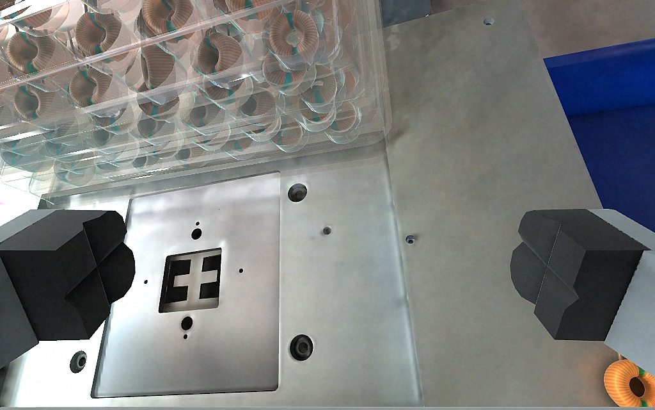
Along the camera's viewing axis, pixel column 574, row 93 is 0.348 meters out.
The camera is separated from pixel column 68, row 222 by 0.060 meters.
The range from the camera to pixel column 534, row 409 is 0.021 meters.
Of the two, pixel column 109, row 282 and pixel column 572, row 104, the one nearest the camera is pixel column 109, row 282.
The distance from the camera to pixel column 97, row 318 comes out to 0.062 meters.
